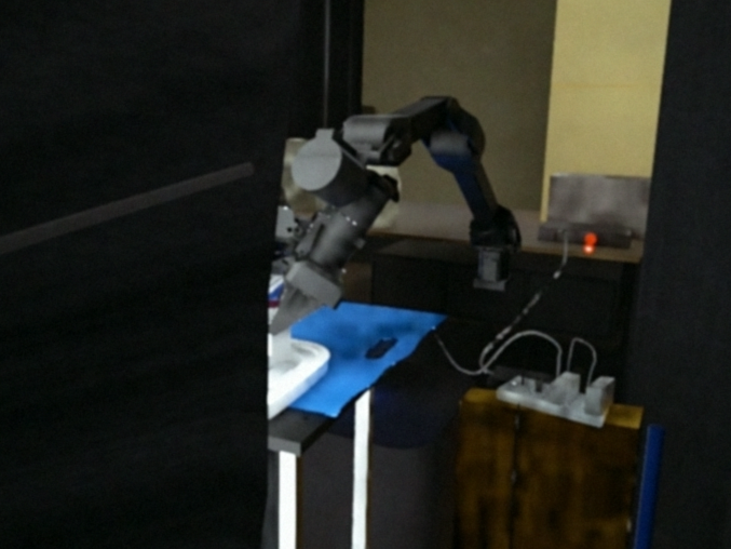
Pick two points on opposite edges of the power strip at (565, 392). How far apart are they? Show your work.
Actual size ≈ 21.9 cm
Edge pixels: (513, 379), (612, 404)
Apparent size = √((612 − 513)² + (404 − 379)²) = 102 px
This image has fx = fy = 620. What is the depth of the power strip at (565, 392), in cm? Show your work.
Distance from the camera = focal length × actual size ÷ apparent size = 620 × 21.9 ÷ 102 = 133.1 cm
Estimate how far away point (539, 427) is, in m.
1.286
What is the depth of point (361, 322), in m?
0.918
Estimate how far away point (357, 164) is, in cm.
64.4
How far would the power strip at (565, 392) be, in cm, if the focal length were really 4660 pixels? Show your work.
Distance from the camera = focal length × actual size ÷ apparent size = 4660 × 21.9 ÷ 102 = 1000.5 cm
